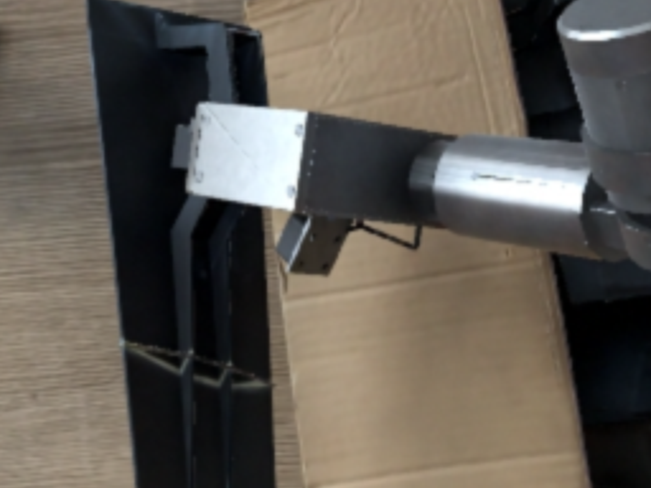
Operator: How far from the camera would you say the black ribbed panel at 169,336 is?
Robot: 814 millimeters
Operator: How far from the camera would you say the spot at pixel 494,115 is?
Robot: 924 millimeters
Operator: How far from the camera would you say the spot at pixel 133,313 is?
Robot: 802 millimeters
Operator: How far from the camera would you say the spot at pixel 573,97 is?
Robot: 987 millimeters
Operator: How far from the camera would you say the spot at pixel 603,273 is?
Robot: 964 millimeters
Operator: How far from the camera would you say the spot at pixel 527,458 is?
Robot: 863 millimeters
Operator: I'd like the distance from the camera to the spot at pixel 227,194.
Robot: 681 millimeters
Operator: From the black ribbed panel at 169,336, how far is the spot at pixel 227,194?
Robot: 157 millimeters
